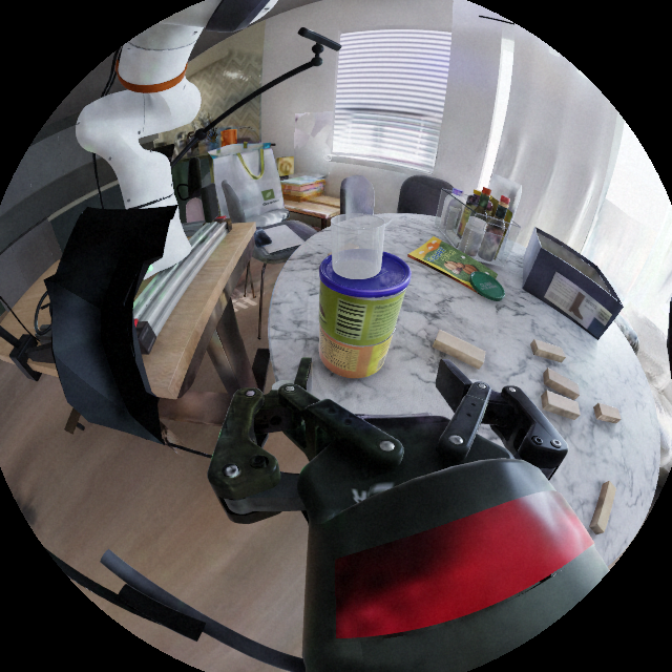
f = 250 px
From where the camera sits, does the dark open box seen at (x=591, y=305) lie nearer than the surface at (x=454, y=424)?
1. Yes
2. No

2

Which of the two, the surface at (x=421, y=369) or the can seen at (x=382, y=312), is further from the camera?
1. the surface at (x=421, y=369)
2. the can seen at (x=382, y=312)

1

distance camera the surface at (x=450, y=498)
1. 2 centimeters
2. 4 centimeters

2

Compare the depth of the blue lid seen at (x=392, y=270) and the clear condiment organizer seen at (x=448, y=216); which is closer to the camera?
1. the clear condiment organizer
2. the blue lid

2

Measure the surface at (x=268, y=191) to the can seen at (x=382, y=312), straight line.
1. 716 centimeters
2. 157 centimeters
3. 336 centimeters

2

